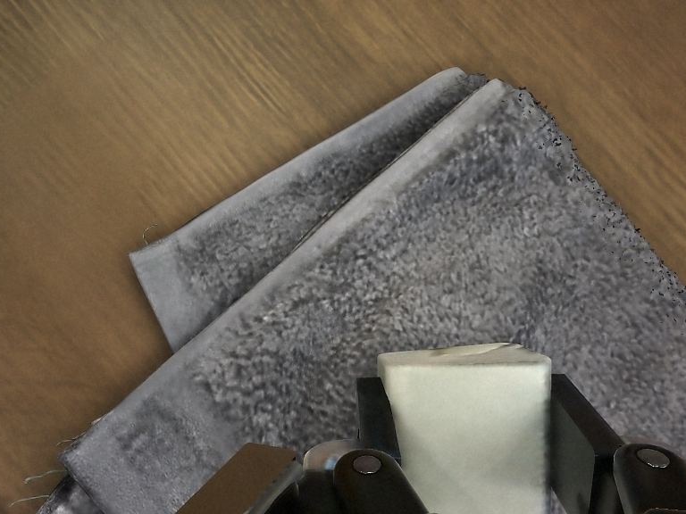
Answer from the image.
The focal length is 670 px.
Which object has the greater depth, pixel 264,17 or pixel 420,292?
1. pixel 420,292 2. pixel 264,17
2. pixel 264,17
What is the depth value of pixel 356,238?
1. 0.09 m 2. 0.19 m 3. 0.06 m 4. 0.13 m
2. 0.19 m
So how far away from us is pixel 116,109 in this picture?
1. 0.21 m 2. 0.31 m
1. 0.21 m
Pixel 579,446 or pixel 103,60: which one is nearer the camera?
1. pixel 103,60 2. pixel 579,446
2. pixel 579,446
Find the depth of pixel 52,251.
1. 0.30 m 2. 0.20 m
2. 0.20 m
